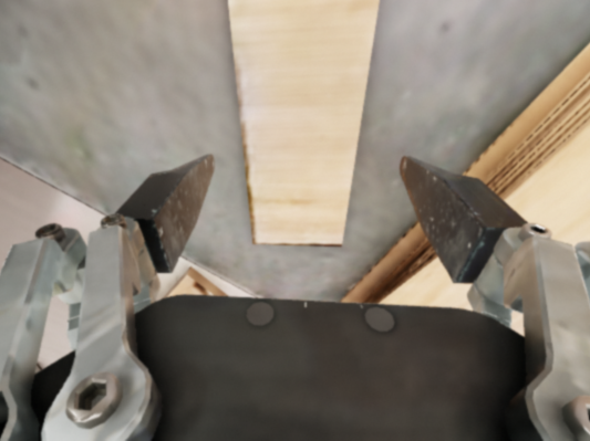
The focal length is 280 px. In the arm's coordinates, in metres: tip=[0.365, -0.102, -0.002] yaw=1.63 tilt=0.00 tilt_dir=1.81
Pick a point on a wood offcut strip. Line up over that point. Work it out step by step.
Wood offcut strip: pixel (299, 137)
Where the gripper would land: (303, 136)
Error right in the picture ≈ -0.002 m
Error up in the picture ≈ -0.001 m
Picture right, in the arm's axes = (cos(yaw), sin(yaw)) = (cos(1.63), sin(1.63)) = (-0.059, 0.998)
Picture up, in the arm's axes = (-sin(yaw), cos(yaw)) = (-0.998, -0.059)
Move = error right × picture right + error up × picture up = -0.002 × (-0.059, 0.998) + (-0.001) × (-0.998, -0.059) = (0.001, -0.002) m
Goal = tip + move = (0.365, -0.102) + (0.001, -0.002) = (0.366, -0.104) m
Length of the move = √(0.001² + (-0.002)²) = 0.002 m
Lined up already (within 0.02 m)? 0.002 < 0.02, so yes
